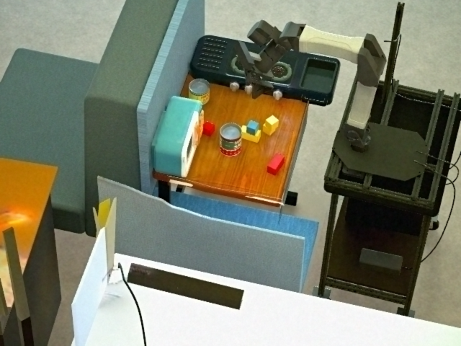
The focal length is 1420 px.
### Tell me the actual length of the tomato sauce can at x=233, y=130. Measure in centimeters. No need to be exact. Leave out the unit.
10

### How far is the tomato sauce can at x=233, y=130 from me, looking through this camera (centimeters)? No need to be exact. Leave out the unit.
434

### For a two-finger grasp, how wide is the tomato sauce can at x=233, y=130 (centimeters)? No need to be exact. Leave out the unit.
7

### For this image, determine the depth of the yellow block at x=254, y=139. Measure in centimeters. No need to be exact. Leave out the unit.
440

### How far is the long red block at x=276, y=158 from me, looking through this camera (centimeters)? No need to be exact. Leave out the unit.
433

